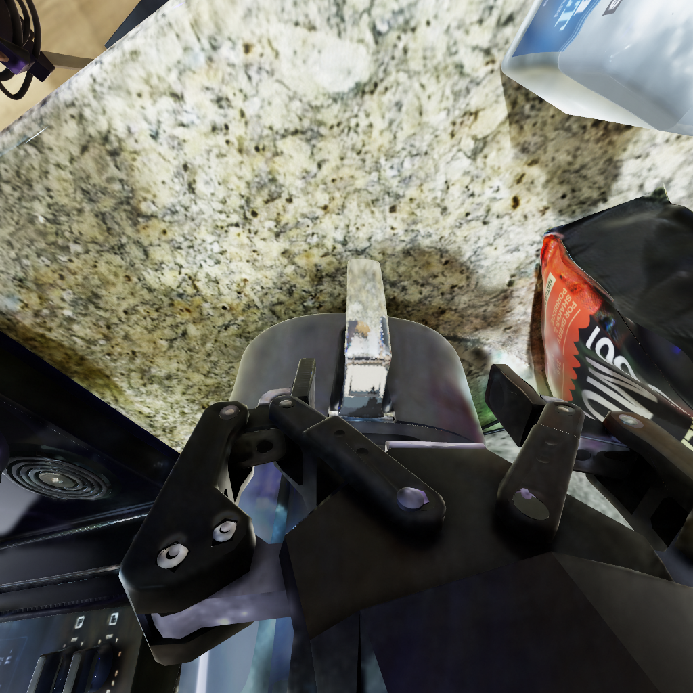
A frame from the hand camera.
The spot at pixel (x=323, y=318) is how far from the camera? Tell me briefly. 31.3 centimeters.
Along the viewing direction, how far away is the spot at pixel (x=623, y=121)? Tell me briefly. Looks like 19.0 centimeters.
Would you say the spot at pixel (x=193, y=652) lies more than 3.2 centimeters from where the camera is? yep
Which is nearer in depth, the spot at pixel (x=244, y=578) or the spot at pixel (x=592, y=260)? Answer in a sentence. That would be the spot at pixel (x=244, y=578).
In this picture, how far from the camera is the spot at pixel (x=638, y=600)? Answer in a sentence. That's 3.6 centimeters.
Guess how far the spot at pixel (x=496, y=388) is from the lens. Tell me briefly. 14.9 centimeters or so.
